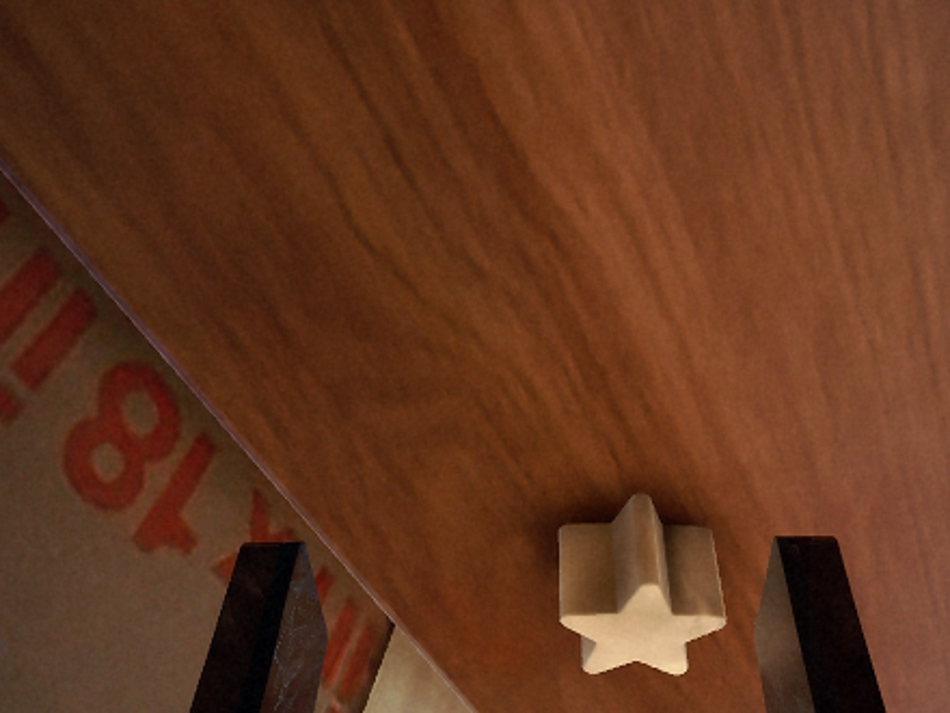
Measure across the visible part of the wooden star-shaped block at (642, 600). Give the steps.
Actual size: about 3.7 cm
Edges: (642, 493), (642, 662)
Size in pixels = 662 - 493 = 169 px
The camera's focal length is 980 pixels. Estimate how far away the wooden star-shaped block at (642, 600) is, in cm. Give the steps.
Distance from the camera = focal length * actual size / size in pixels = 980 * 3.7 / 169 = 21.5 cm
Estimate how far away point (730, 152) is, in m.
0.161
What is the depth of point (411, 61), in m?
0.151
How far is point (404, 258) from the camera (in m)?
0.175
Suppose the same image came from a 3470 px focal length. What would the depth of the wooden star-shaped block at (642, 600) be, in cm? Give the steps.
Distance from the camera = focal length * actual size / size in pixels = 3470 * 3.7 / 169 = 76.0 cm
